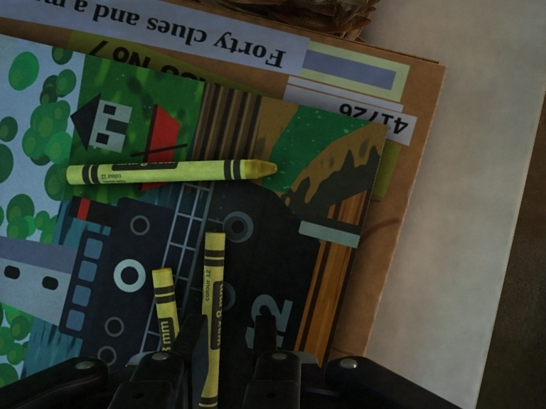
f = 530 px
camera proximity the surface at (32, 405) vs the surface at (158, 20) = surface at (32, 405)
sensor-to-yellow crayon at (99, 174) distance (centimetres) = 22.1
3D dist the surface at (32, 405) to the yellow crayon at (99, 174) (centimetres) = 11.8
the surface at (118, 48) depth (centimetres) = 23.8
depth order the surface at (459, 34) vs the surface at (356, 197) - farther = surface at (459, 34)
the surface at (295, 309) observed depth (centimetres) = 22.1
measured distance the surface at (295, 309) to the surface at (356, 197) (centimetres) = 5.3
the surface at (325, 141) z distance from camera (centimetres) = 22.0
